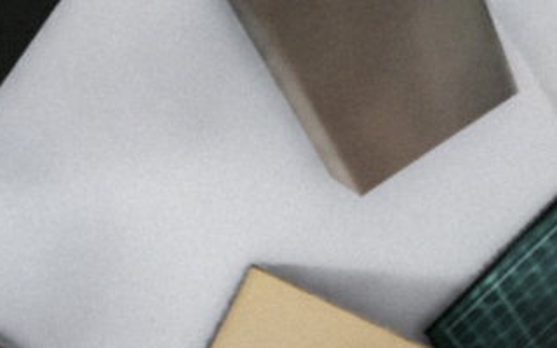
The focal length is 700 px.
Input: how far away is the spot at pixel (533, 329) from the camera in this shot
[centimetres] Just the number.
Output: 35.8
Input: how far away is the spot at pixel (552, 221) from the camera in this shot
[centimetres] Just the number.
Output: 33.4
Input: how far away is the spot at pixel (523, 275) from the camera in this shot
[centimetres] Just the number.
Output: 33.9
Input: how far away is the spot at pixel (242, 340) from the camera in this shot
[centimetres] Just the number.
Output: 26.8
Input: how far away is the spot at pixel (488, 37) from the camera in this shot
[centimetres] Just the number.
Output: 25.4
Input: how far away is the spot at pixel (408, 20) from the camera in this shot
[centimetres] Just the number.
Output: 23.5
